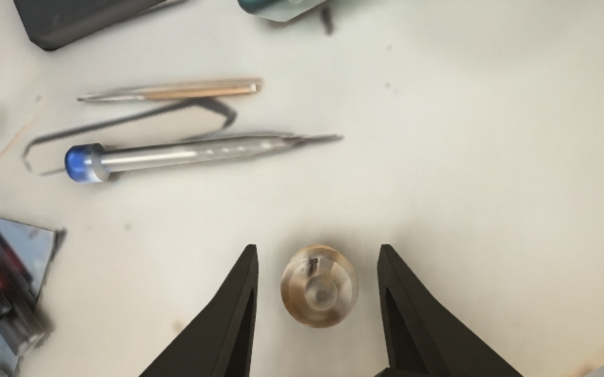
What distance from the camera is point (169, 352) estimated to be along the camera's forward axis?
0.270 feet

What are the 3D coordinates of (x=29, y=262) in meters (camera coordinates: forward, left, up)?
(0.168, 0.126, -0.034)

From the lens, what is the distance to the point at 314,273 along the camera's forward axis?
0.123 meters

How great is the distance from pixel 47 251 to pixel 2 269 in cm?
2.1

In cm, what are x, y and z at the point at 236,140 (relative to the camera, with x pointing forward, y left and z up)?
(16.5, 3.0, 2.2)

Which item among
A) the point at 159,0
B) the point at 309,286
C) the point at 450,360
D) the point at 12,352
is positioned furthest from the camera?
the point at 159,0

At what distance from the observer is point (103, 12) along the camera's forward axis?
0.566ft

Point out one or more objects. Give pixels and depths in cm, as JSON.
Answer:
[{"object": "small bottle", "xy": [319, 258], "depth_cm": 12.6}, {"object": "orange slender rod", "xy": [216, 90], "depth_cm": 17.2}, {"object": "silver screwdriver", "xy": [78, 160], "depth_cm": 15.7}, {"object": "pale blue card", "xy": [25, 256], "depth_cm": 16.8}]

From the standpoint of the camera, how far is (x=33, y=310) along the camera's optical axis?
16.6cm

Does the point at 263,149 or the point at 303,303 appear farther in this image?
the point at 263,149

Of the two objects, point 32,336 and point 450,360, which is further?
point 32,336

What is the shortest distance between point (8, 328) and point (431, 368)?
174 mm

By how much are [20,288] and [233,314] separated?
0.132m

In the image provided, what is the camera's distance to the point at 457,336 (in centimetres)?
8.7

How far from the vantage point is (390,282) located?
11.9 cm

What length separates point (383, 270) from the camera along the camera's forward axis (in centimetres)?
12.9

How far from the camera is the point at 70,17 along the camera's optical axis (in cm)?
16.8

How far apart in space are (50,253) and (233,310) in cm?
12.2
